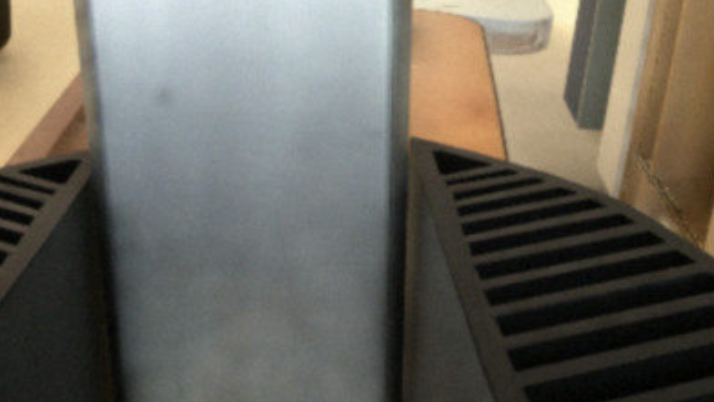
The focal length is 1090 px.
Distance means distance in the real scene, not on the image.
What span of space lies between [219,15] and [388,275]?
0.079ft

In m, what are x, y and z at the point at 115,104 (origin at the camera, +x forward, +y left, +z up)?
(0.079, 0.018, 0.007)

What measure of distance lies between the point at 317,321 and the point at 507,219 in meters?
0.019

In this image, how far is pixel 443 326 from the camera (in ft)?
0.234

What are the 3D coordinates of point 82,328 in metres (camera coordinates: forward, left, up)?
(0.085, 0.021, -0.010)

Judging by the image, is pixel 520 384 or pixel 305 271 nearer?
pixel 520 384

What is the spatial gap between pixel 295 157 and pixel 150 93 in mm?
12

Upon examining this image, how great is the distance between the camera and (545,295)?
6.6cm

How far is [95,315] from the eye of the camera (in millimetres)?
89

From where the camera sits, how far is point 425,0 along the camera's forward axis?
0.812 m

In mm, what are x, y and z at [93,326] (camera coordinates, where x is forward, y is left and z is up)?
(88, 21, -10)

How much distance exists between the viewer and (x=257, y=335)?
0.286ft

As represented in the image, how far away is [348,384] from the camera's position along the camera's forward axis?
0.089m

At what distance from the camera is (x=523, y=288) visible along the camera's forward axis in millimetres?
68

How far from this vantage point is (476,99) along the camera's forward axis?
0.585 metres

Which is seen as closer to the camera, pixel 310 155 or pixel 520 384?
pixel 520 384

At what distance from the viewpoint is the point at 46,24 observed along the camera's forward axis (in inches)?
21.92

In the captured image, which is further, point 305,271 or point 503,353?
point 305,271

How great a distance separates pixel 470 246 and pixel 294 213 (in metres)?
0.016

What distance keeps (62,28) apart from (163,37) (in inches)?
19.71

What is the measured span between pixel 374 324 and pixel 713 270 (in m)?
0.028
